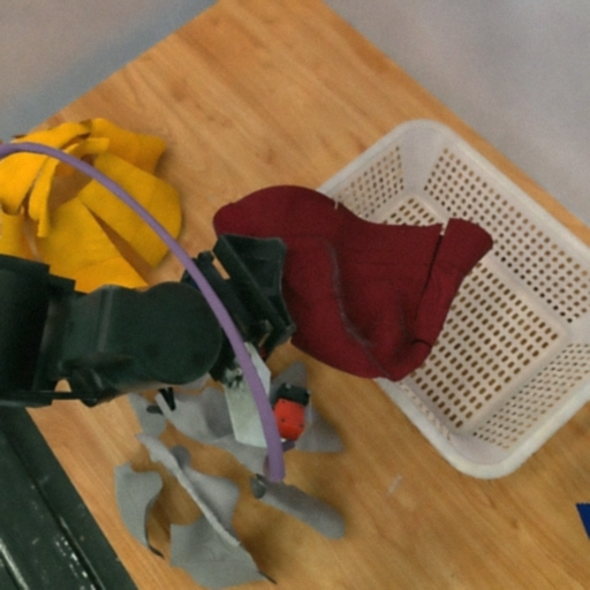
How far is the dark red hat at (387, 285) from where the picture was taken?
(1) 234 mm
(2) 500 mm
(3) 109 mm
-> (2) 500 mm
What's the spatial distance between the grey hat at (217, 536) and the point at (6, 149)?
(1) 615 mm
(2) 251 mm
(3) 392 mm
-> (3) 392 mm
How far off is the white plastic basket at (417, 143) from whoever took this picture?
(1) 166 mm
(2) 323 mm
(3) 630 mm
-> (3) 630 mm
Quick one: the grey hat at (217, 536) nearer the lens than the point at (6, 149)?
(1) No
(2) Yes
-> (1) No
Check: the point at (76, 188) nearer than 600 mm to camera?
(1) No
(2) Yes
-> (1) No
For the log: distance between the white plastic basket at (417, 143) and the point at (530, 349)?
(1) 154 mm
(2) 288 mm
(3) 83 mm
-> (2) 288 mm
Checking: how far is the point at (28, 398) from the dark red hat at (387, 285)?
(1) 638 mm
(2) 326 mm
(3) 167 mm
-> (2) 326 mm
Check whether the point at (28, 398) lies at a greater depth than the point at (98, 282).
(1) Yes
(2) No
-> (2) No
